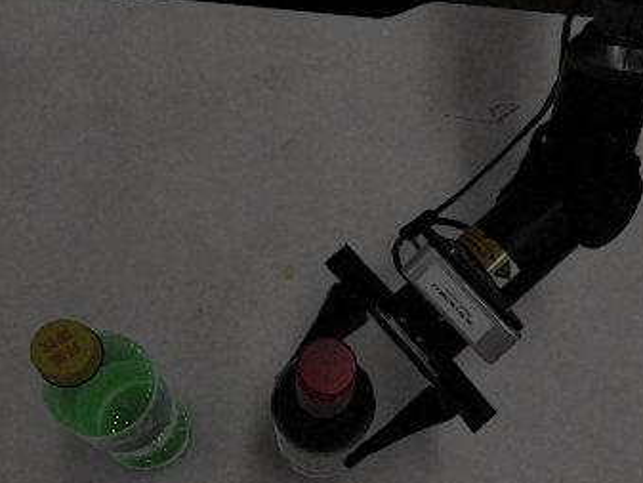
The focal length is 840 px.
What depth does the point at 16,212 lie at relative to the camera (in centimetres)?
71.6

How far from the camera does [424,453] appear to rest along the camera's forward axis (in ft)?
2.113

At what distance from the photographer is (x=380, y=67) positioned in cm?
77.5

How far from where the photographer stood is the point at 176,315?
0.685 meters

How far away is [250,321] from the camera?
2.243 feet

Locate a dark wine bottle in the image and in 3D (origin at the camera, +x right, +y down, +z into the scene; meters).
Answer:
(302, 432), at (-0.011, 0.106, 0.464)

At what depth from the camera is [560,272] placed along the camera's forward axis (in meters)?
0.703

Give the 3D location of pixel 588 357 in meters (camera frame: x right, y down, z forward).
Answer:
(0.221, 0.096, 0.674)

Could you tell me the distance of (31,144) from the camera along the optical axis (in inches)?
29.13

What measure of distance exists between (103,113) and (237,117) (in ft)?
0.363

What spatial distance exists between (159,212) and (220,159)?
69 mm

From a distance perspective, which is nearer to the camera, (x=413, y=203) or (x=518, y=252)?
(x=518, y=252)

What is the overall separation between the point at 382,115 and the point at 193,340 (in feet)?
0.843

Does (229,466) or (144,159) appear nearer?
(229,466)

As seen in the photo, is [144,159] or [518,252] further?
[144,159]

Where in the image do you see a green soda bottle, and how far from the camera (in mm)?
(113, 407), 469 mm

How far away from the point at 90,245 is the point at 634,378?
45.6 cm

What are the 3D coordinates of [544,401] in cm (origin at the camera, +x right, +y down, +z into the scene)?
(18.0, 12.9, 66.0)

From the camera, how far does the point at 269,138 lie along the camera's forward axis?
0.746 meters
